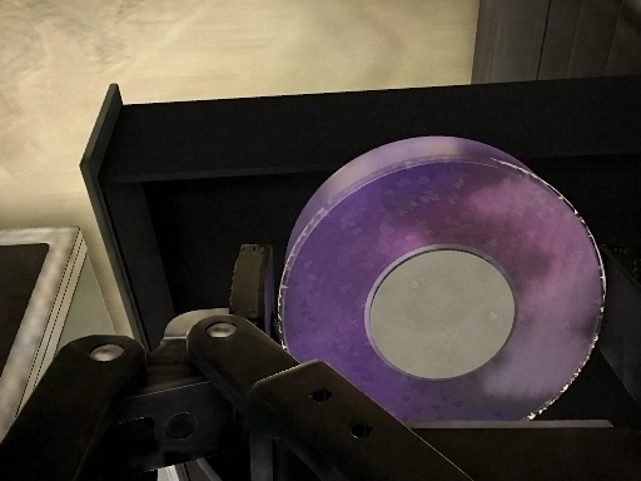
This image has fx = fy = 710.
Input: Compare pixel (215, 36) with pixel (179, 113): which one is closer to the camera?
Output: Pixel (179, 113)
Input: Can you tell how far pixel (525, 135) is from the camera?
Output: Roughly 0.212 metres
Input: How far back from the lens is pixel (149, 78)?
Output: Roughly 0.581 metres
